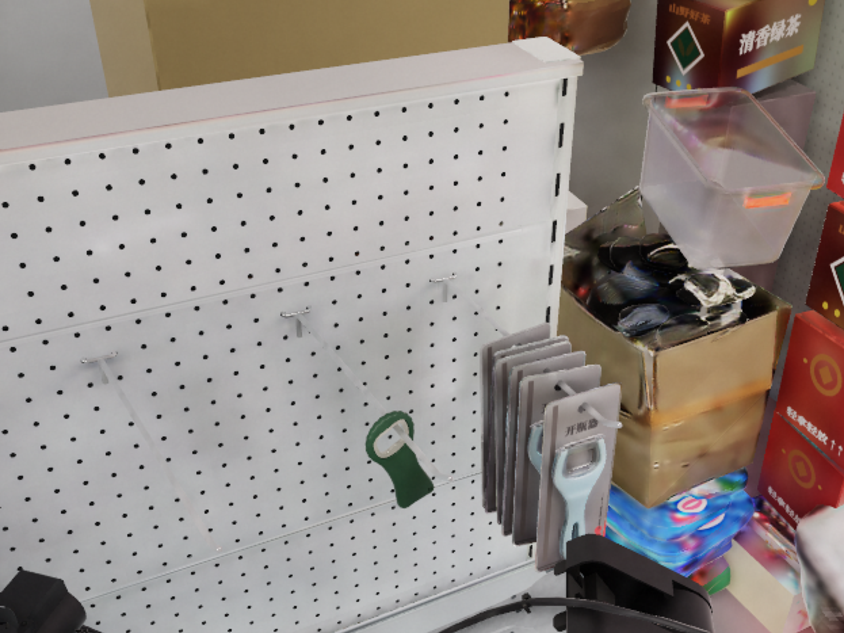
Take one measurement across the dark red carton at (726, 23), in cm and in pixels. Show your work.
Actual span ≈ 38.0 cm
Edges: (655, 19), (819, 30)
Span in the image = √((819 - 655)² + (30 - 19)²) = 164 px
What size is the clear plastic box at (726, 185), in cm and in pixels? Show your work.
Actual span ≈ 41.7 cm
Edges: (645, 95), (782, 247)
Span in the image = √((782 - 645)² + (247 - 95)²) = 205 px
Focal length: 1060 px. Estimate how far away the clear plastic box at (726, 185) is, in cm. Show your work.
Depth = focal length · actual span / span in the image = 1060 · 41.7 / 205 = 215.6 cm
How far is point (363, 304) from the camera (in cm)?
100.0
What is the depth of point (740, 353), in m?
2.210
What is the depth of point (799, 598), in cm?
239.1
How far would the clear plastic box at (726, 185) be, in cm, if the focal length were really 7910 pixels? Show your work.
Depth = focal length · actual span / span in the image = 7910 · 41.7 / 205 = 1609.0 cm
